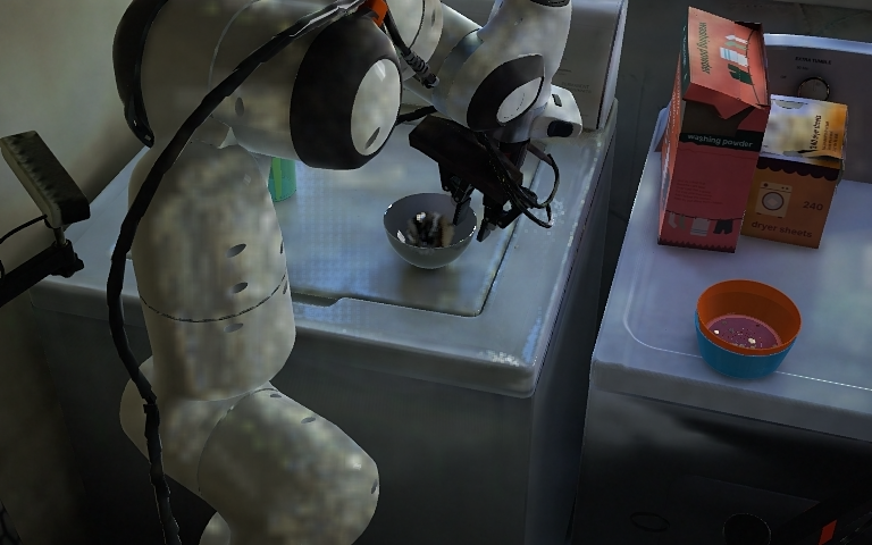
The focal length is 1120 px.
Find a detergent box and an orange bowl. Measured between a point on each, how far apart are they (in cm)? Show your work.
Detergent box: at (719, 140), depth ≈ 140.7 cm
Orange bowl: at (778, 310), depth ≈ 133.9 cm
Gap across the image ≈ 21.8 cm
Depth gap = 140.7 − 133.9 = 6.8 cm
Distance = √(gap across the image² + depth gap²) = √(21.8² + 6.8²) = 22.8 cm
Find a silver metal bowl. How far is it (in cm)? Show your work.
Location: (422, 236)
Edge pixels: (385, 230), (475, 230)
Span in pixels = 475 − 385 = 90 px
Actual span ≈ 11.8 cm
Depth = focal length × actual span / span in pixels = 1120 × 11.8 / 90 = 146.8 cm
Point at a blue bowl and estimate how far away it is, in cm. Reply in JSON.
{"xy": [727, 366], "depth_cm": 129.4}
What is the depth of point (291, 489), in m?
0.871
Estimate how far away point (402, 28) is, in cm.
88.1
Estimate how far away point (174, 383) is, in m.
0.846
